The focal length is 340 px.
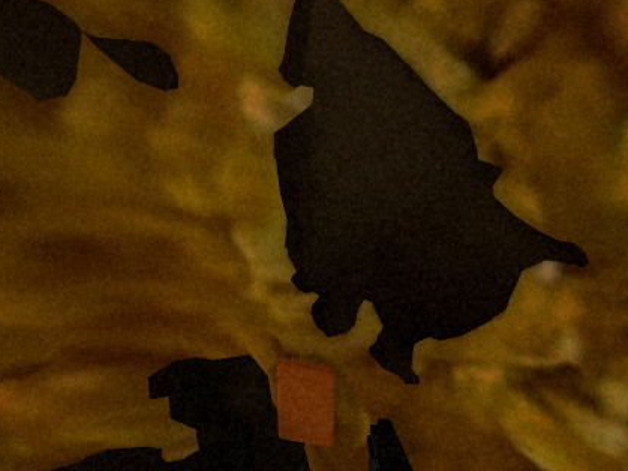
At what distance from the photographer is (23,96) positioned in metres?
0.072

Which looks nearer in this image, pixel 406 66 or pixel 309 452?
pixel 406 66

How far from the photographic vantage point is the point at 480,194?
106mm

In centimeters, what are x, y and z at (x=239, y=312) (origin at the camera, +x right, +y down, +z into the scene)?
(-2.6, 2.6, 11.8)

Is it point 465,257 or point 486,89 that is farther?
point 465,257

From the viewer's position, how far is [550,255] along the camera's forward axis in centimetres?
10.7

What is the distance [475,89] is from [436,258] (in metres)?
0.058

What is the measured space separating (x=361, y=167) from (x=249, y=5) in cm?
5.4

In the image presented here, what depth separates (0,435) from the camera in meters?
0.087

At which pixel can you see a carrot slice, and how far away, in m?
(296,387), 0.111 m

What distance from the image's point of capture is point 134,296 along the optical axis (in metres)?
0.095

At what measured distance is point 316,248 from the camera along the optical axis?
126 millimetres

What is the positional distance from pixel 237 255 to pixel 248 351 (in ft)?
0.132

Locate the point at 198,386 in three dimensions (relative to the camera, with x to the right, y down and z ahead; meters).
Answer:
(-0.049, 0.065, 0.149)

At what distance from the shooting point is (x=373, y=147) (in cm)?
10.6

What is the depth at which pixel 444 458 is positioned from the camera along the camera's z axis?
123 millimetres

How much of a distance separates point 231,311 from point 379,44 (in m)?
0.094

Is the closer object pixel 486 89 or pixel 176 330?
pixel 486 89
